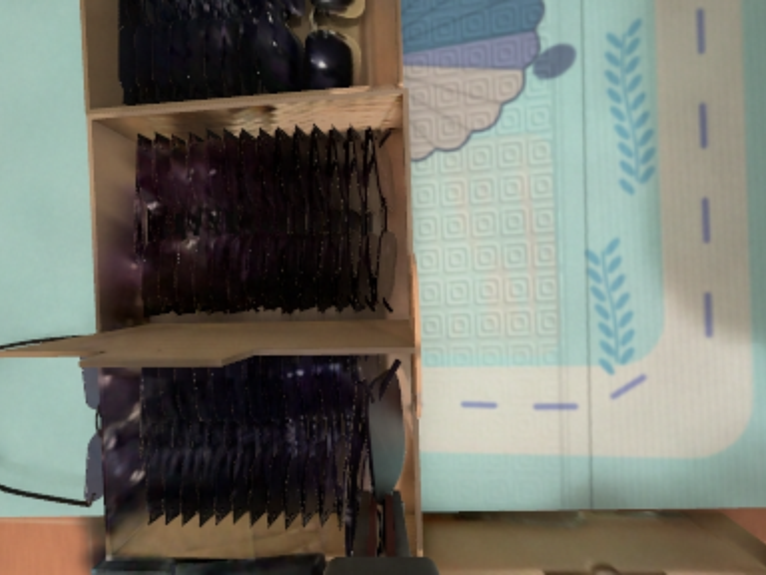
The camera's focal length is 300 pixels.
Prompt: For the fingers to point straight at the cardboard tray box at pixel <96, 56>, how much horizontal and vertical travel is needed in cm?
Response: 21.1 left / 27.2 up

Prompt: How far forward until the jaws are level with the cardboard tray box at pixel <96, 56> in cm?
Response: 9.5

